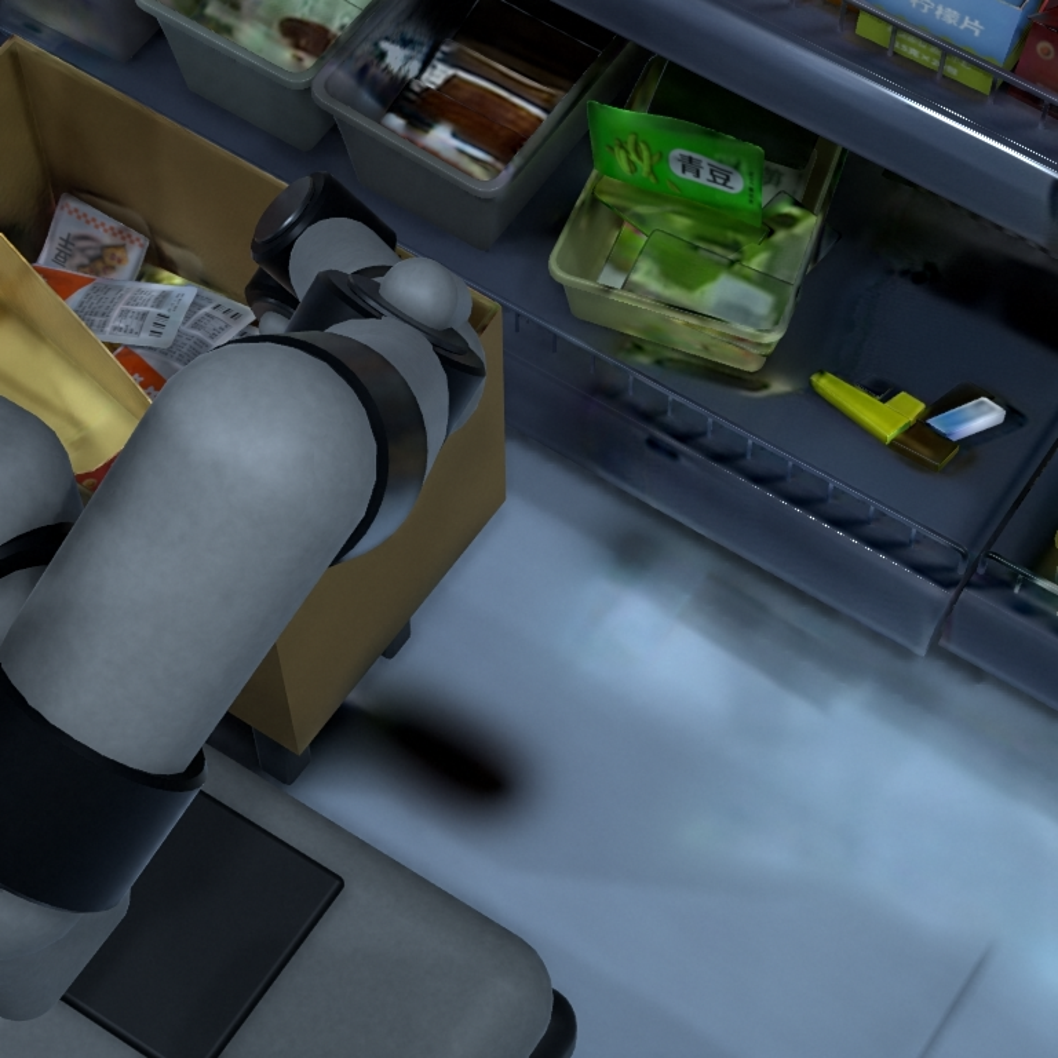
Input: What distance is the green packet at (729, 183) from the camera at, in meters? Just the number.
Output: 1.71
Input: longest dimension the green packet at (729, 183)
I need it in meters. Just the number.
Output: 0.12
